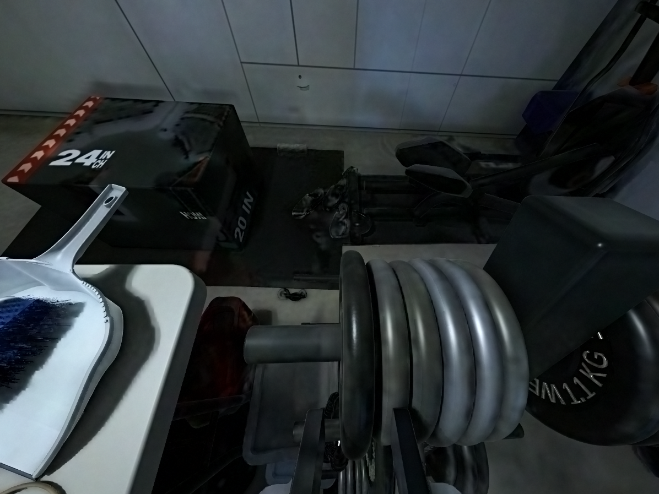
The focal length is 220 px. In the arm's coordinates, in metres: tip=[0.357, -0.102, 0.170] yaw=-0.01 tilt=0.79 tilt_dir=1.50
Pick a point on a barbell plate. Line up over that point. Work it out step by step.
Barbell plate: pixel (359, 318)
Where the gripper would land: (348, 404)
Gap right in the picture ≈ -0.001 m
Gap up in the picture ≈ 0.044 m
Picture right, in the arm's axes = (cos(yaw), sin(yaw)) = (cos(-0.01), sin(-0.01)) = (1.000, -0.010)
Picture up, in the arm's axes = (-sin(yaw), cos(yaw)) = (0.010, 1.000)
Move = gap right × picture right + gap up × picture up = -0.001 × (1.000, -0.010) + 0.044 × (0.010, 1.000) = (-0.001, 0.044) m
Goal = tip + move = (0.357, -0.102) + (-0.001, 0.044) = (0.356, -0.058) m
Distance to move = √((-0.001)² + 0.044²) = 0.044 m
Lined up before moving (within 0.02 m)? 0.044 ≥ 0.02, so no
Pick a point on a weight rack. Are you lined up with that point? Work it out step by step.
Weight rack: pixel (584, 248)
Where the gripper would land: (348, 404)
Gap right in the picture ≈ 0.089 m
Gap up in the picture ≈ 0.067 m
Picture right, in the arm's axes = (cos(yaw), sin(yaw)) = (cos(-0.01), sin(-0.01)) = (1.000, -0.010)
Picture up, in the arm's axes = (-sin(yaw), cos(yaw)) = (0.010, 1.000)
Move = gap right × picture right + gap up × picture up = 0.089 × (1.000, -0.010) + 0.067 × (0.010, 1.000) = (0.090, 0.066) m
Goal = tip + move = (0.357, -0.102) + (0.090, 0.066) = (0.447, -0.036) m
Distance to move = √(0.090² + 0.066²) = 0.112 m
Lined up (within 0.02 m)? 0.112 ≥ 0.02, so no
